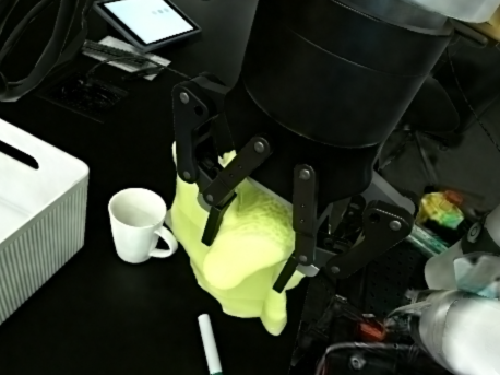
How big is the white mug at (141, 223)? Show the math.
Actual size: about 11.9 cm
Endpoints: (133, 188), (149, 257)
Apparent size = sqrt((149 - 133)^2 + (257 - 188)^2) = 71 px
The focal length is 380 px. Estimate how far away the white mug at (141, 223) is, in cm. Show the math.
Distance from the camera = focal length * actual size / apparent size = 380 * 11.9 / 71 = 63.7 cm
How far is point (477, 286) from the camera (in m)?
0.418
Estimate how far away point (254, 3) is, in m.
1.587
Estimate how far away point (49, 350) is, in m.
0.504
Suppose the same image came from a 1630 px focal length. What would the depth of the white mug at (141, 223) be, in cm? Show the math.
Distance from the camera = focal length * actual size / apparent size = 1630 * 11.9 / 71 = 273.2 cm
